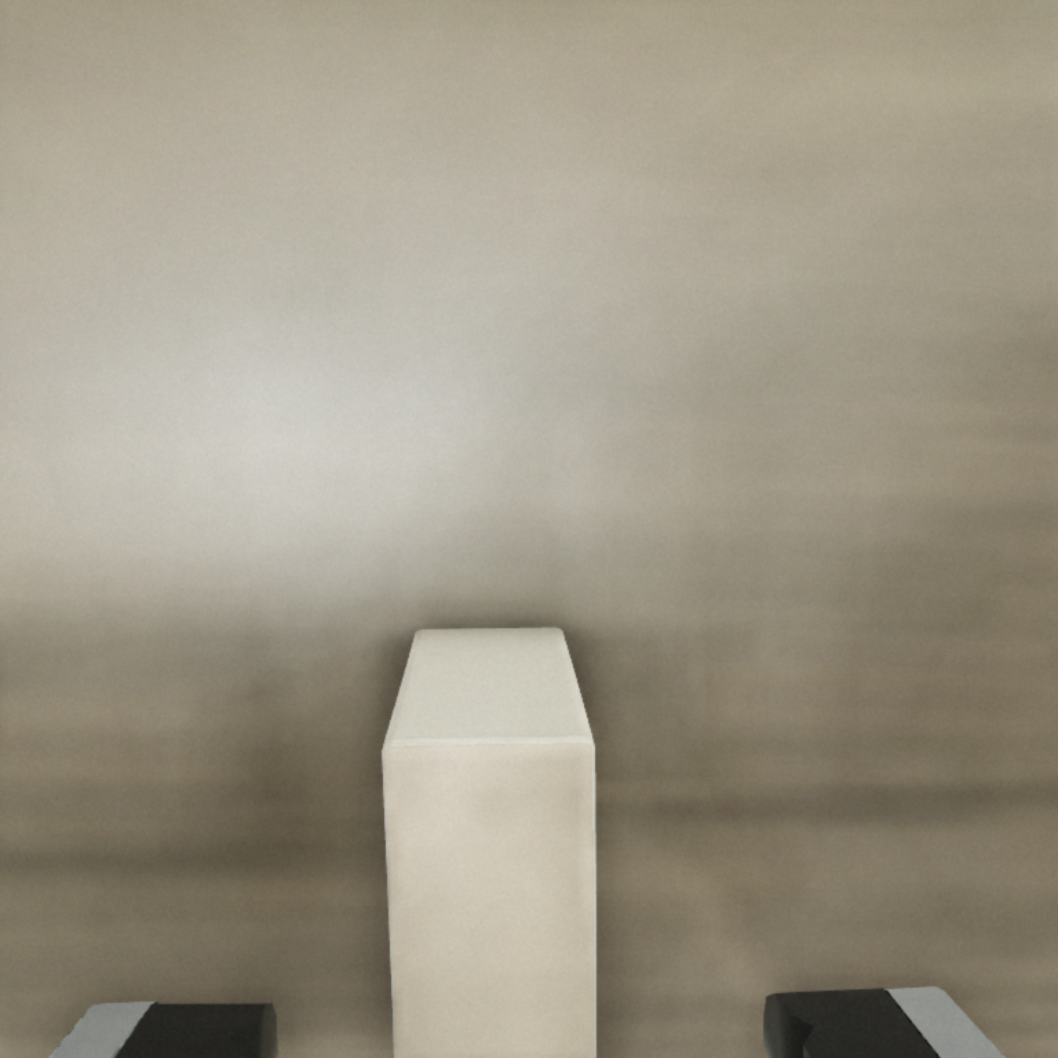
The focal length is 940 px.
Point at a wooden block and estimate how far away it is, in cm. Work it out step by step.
Pixel: (459, 841)
Endpoints: (386, 844), (595, 842)
Apparent size = √((595 − 386)² + (844 − 842)²) = 209 px
True size ≈ 1.4 cm
Depth = focal length × true size ÷ apparent size = 940 × 1.4 ÷ 209 = 6.3 cm
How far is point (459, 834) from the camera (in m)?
0.063
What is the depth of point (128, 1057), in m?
0.070
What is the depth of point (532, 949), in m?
0.065
